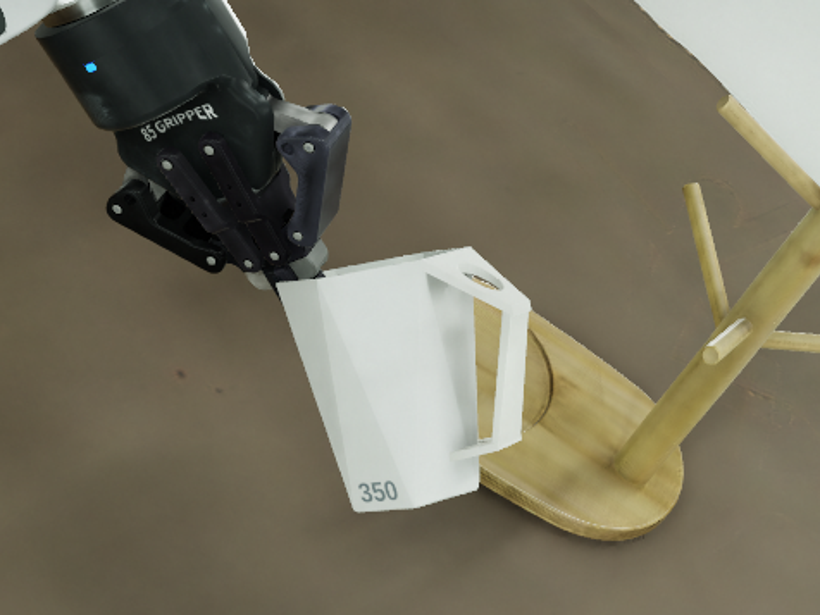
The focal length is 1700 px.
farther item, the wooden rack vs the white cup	wooden rack
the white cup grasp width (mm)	97
